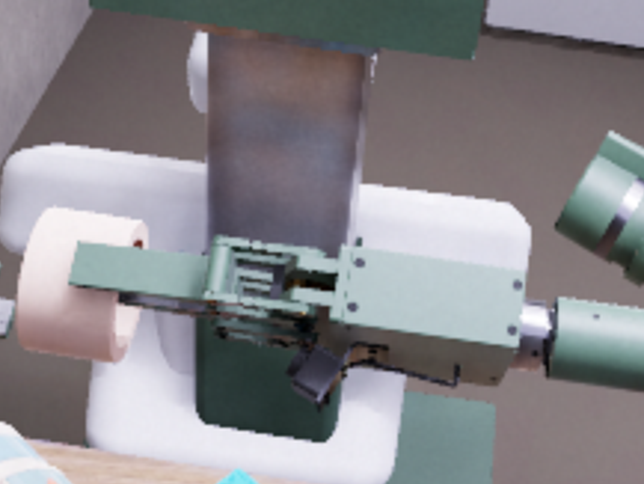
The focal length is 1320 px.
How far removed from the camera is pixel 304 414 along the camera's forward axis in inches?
51.14

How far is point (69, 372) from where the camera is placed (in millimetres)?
2274

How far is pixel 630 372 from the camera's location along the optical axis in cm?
66.2

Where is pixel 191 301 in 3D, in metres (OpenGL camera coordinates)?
(-0.066, -0.030, -0.679)

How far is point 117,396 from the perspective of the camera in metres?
1.334

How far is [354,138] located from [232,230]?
0.151m

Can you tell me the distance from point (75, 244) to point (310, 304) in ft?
0.445

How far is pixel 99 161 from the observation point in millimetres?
1305

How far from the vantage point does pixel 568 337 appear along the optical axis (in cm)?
66.2

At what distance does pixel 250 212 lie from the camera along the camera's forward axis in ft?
3.766

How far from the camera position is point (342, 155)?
109.3 centimetres

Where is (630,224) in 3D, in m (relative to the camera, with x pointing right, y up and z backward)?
(0.224, 0.013, -0.942)
